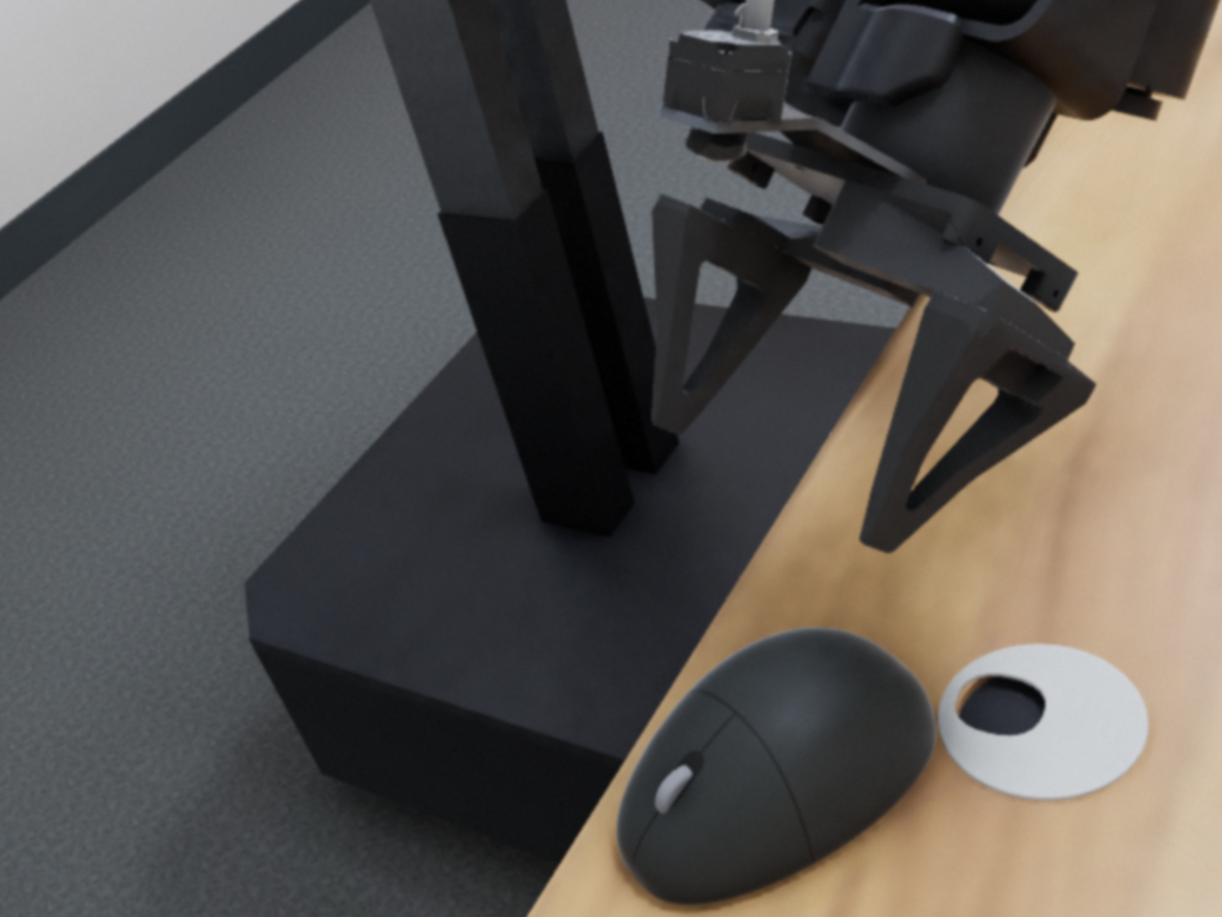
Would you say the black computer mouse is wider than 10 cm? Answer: no
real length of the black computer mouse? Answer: around 11.6 cm
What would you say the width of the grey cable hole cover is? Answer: around 6.8 cm
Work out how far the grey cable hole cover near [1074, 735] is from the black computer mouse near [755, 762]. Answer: around 11.4 cm
